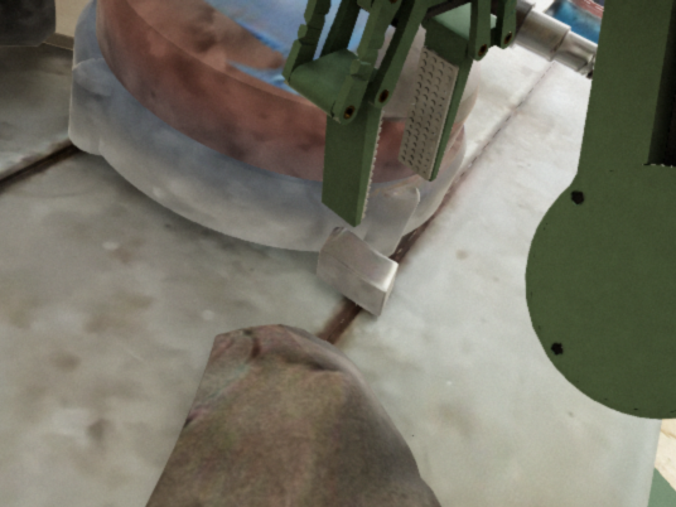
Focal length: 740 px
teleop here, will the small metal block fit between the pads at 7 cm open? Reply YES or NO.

YES

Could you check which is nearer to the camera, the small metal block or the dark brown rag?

the dark brown rag

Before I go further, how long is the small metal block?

roughly 4.6 cm

